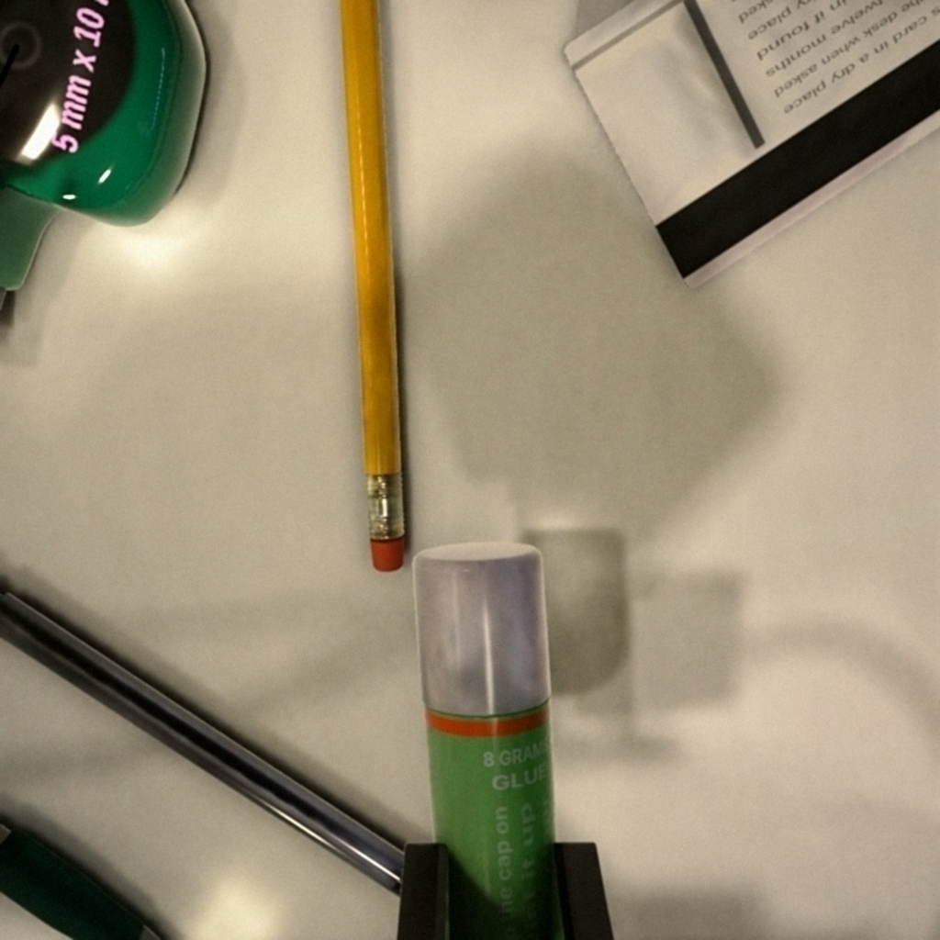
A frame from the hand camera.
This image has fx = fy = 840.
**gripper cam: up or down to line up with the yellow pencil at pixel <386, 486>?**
Up.

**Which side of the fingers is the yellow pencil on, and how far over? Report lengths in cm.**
Left by 2.2 cm.

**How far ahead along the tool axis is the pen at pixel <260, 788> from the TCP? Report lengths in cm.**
4.3 cm.

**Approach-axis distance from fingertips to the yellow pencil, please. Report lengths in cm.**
5.6 cm.

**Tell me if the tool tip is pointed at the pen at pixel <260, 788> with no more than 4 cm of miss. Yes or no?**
No.

